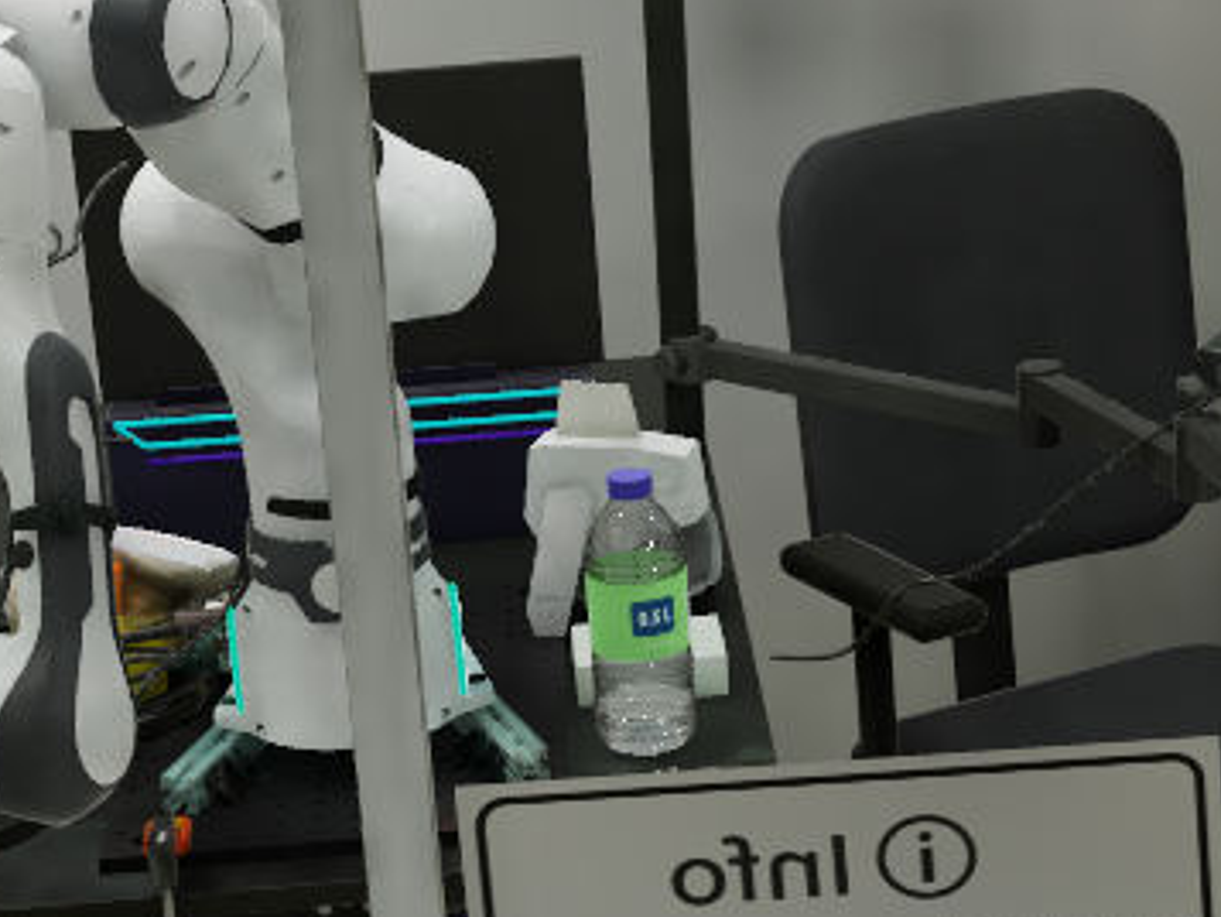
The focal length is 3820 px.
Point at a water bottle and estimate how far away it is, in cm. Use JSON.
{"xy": [648, 593], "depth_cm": 250.5}
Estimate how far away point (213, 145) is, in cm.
229.7
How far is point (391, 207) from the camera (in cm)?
237.1
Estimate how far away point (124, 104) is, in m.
2.114
